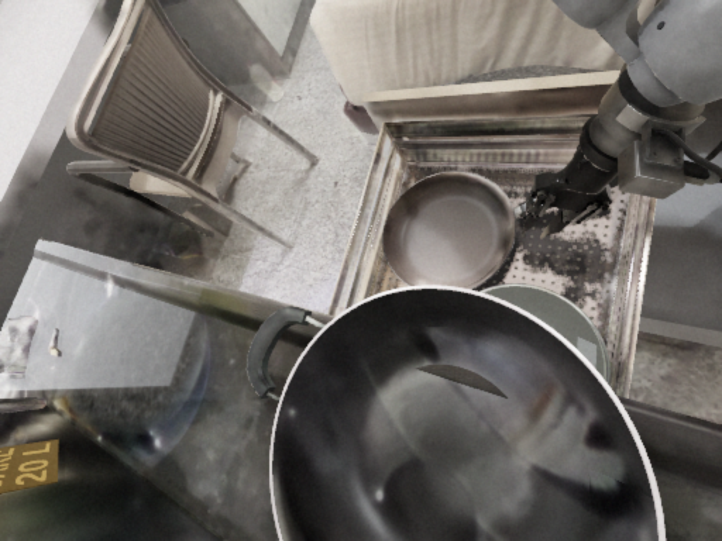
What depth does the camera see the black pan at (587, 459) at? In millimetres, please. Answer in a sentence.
The black pan at (587, 459) has a depth from the camera of 208 mm.
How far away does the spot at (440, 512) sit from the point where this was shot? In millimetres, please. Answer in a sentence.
Measured from the camera, the spot at (440, 512) is 248 mm away.
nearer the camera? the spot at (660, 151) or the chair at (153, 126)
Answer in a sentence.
When the spot at (660, 151) and the chair at (153, 126) are compared by distance to the camera, the closer is the spot at (660, 151).
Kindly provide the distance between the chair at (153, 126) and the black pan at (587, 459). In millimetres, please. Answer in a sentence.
distance from the chair at (153, 126) to the black pan at (587, 459) is roughly 1066 mm
